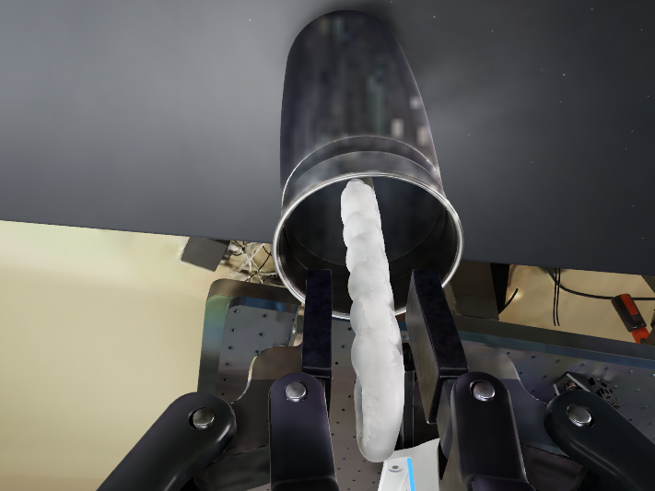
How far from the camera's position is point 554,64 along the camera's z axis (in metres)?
0.390

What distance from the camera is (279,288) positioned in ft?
1.721

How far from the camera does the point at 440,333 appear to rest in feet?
0.389

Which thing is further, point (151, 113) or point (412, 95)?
point (151, 113)

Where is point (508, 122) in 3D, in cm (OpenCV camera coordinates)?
(15.7, -10.6, 42.2)

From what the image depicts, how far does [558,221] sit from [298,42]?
0.313 metres

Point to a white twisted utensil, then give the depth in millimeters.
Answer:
(372, 264), 136 millimeters

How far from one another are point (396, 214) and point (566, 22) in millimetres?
219

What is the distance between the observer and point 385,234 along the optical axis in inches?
11.21

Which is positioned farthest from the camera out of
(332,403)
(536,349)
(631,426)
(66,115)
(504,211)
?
(332,403)

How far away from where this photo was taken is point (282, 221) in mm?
200

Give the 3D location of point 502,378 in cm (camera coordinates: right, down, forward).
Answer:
(4.0, 3.0, 11.1)

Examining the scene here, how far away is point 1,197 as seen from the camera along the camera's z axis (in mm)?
464

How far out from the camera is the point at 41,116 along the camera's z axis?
41.3 cm

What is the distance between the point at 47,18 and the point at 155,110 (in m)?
0.098

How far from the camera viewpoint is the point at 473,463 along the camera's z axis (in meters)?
0.089

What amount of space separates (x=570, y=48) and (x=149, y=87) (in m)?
0.339

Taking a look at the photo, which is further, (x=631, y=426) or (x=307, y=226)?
(x=307, y=226)
